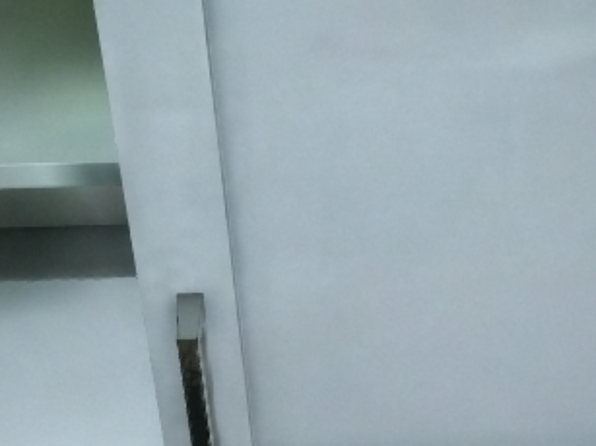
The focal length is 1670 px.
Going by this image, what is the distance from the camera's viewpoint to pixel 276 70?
88.8cm

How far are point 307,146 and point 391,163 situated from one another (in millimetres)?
47

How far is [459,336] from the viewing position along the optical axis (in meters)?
1.000

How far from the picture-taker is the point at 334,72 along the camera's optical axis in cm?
88.8

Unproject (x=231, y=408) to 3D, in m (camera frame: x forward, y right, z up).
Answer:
(1.032, -0.041, -0.114)

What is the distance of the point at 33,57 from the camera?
1071 millimetres

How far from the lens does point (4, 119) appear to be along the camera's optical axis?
1.017 m

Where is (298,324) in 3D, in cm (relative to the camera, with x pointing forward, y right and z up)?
(99.9, 0.0, -6.1)

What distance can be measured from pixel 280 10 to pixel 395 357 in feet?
0.823

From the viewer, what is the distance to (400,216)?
0.946m

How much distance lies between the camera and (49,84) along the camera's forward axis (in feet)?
3.428

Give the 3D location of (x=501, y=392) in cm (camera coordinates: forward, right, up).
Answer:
(102.8, 12.6, -10.5)

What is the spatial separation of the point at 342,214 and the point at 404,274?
57 millimetres

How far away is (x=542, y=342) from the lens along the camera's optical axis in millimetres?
1001

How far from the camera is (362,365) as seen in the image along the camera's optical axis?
3.338ft
